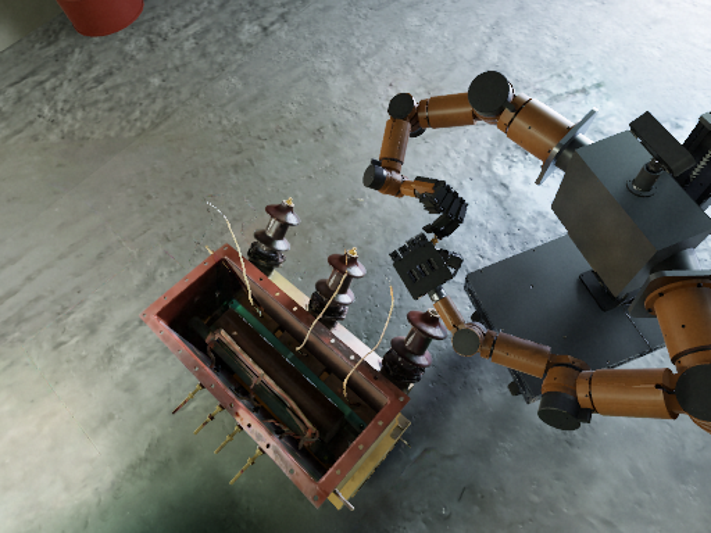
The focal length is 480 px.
Check whether the distance from the camera to the brown insulator at <357, 269> exceeds 3 meters. Answer: nope
Check whether the distance from the camera to the spot at <435, 163> exceeds 4 meters. Answer: nope
Check whether the distance from the camera to the spot at <302, 239> exceeds 6 meters. Answer: nope
Check whether the distance from the camera to the spot at <581, 343> exceeds 4 meters. Answer: nope
